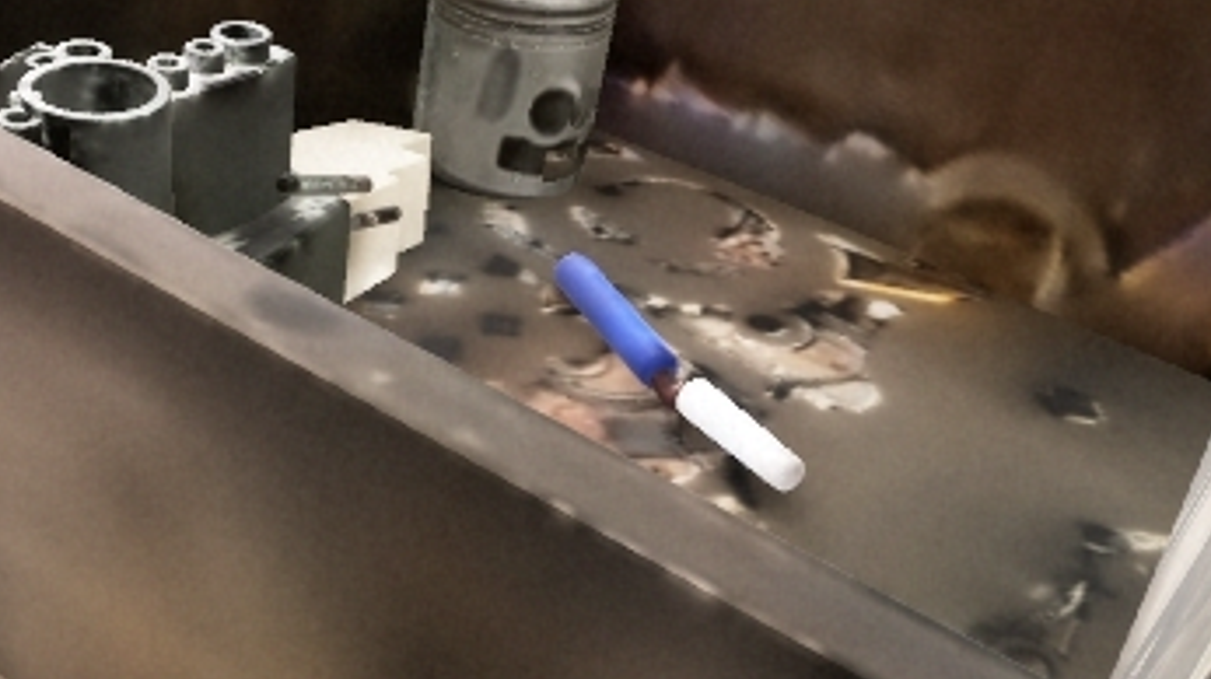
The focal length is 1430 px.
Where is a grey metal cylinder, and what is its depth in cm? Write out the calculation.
Position in the image: (516, 68)
Opposite edges: (423, 54), (601, 83)
Size in the image = √((601 - 423)² + (83 - 54)²) = 180 px
Physical size ≈ 5.0 cm
Distance = focal length · physical size / size in the image = 1430 · 5.0 / 180 = 39.7 cm
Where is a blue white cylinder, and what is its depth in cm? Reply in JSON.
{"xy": [719, 425], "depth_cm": 30.8}
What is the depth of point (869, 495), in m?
0.310
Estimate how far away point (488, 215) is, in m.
0.393
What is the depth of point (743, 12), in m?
0.402
